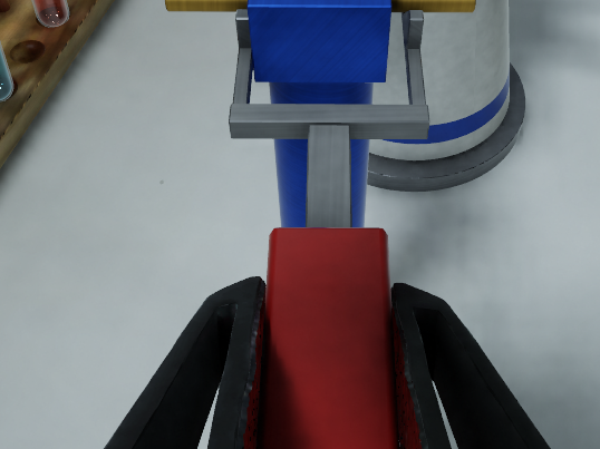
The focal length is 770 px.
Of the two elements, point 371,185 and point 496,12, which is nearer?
point 496,12

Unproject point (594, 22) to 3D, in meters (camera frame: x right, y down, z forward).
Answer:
(0.167, -0.114, 0.430)

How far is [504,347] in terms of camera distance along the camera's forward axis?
309mm

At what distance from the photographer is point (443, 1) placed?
0.16 meters

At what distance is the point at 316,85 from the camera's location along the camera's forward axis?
6.63 inches

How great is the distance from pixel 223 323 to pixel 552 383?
0.23 m

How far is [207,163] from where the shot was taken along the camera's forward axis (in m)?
0.38

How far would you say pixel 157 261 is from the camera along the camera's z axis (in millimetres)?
342

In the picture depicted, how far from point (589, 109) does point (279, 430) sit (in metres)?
0.34

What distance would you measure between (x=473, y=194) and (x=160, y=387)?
291mm

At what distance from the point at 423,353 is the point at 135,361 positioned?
237mm

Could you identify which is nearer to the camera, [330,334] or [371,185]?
[330,334]

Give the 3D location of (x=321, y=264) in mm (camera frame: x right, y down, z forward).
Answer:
(3, 6, 111)

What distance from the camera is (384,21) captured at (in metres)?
0.15

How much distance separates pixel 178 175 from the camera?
0.37 meters

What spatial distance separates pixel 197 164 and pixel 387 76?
0.10 meters

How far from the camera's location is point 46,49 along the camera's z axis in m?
0.41

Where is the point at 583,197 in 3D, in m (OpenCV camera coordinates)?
(0.133, -0.013, 0.354)

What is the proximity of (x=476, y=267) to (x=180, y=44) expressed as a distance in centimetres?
21.1

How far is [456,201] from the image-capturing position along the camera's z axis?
0.36m

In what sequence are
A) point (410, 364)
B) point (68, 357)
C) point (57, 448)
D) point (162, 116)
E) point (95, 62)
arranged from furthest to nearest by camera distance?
point (95, 62)
point (162, 116)
point (68, 357)
point (57, 448)
point (410, 364)

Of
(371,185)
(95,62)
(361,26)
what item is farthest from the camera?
(95,62)

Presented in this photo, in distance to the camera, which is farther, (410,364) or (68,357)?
(68,357)
